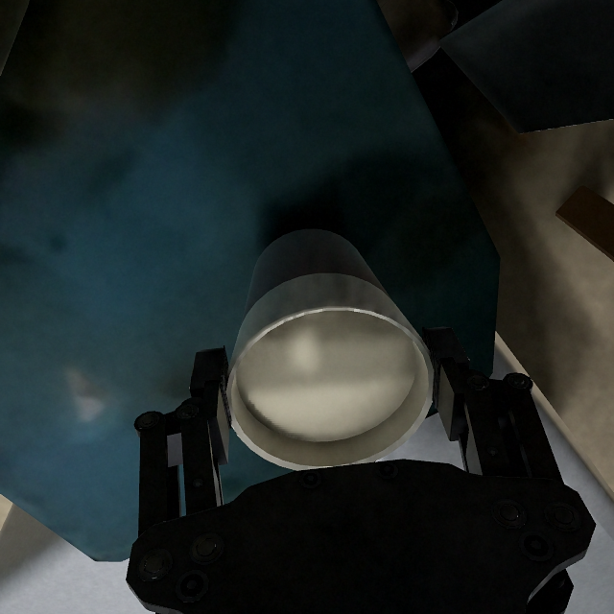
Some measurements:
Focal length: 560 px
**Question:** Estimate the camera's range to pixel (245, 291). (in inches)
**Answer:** 9.7 inches

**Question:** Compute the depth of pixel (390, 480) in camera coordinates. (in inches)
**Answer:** 4.7 inches

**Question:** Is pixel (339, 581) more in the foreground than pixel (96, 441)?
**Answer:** yes

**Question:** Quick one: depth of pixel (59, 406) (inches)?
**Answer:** 10.6 inches

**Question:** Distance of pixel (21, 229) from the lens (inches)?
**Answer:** 8.8 inches

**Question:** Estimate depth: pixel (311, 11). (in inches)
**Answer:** 7.6 inches

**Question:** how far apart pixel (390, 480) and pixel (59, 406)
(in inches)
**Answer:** 8.0 inches

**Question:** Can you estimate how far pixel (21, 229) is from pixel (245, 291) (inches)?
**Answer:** 3.6 inches

